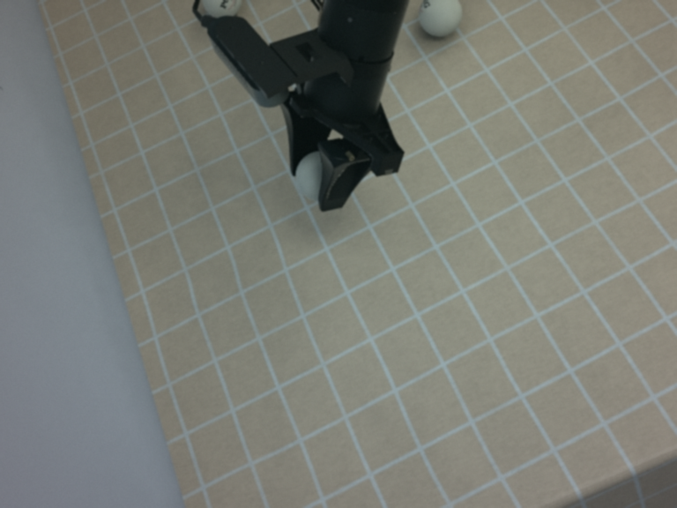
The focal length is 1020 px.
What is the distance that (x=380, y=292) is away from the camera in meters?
0.831

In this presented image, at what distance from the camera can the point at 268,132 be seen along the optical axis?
953mm

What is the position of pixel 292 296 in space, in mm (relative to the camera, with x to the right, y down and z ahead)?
(-39, 36, 851)

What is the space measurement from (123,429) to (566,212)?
1.262 feet

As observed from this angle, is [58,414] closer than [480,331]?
Yes

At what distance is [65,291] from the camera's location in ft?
2.426

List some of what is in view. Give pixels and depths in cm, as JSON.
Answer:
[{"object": "white table tennis ball", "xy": [443, 21], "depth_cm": 92.7}]

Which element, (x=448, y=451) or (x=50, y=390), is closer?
(x=50, y=390)

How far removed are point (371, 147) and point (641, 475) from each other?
11.69 inches

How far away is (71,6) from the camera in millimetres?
1126

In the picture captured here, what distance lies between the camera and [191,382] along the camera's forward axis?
0.834m

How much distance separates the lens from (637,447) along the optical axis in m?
0.710

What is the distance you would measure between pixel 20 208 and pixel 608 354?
439mm

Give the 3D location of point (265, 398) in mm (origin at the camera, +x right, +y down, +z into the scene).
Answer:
(-58, 114, 808)

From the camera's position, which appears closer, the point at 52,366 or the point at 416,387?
the point at 52,366

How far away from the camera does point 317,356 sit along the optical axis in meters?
0.815

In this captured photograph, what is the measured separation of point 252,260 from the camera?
881 millimetres

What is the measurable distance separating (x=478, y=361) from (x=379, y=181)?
197mm
